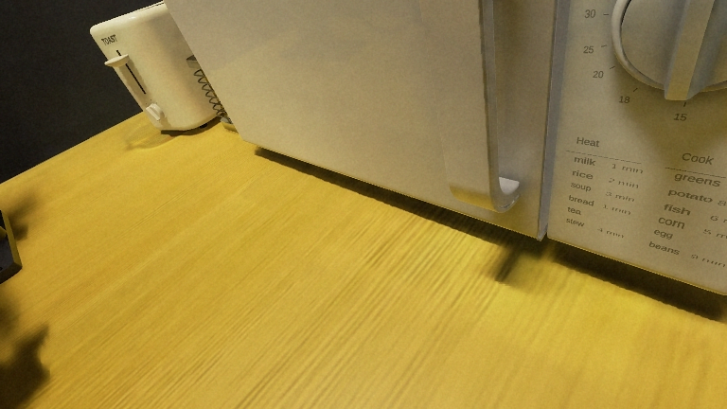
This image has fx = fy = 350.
> Which would the camera see as farther away: the spot at pixel (103, 360) or the spot at pixel (196, 393)?
The spot at pixel (103, 360).
> Report the depth value at the spot at pixel (563, 397).
~15.5 centimeters.
> How far away from the viewer does the spot at pixel (503, 5) sit?
~13.0 centimeters.
> Range to the spot at pixel (558, 11)?
~12.3 centimeters.
> What's the range from the camera to the spot at pixel (247, 276)?
~26.5 centimeters.
> Where along the depth axis is the spot at pixel (319, 113), counting from the camera?
~26.2 centimeters.
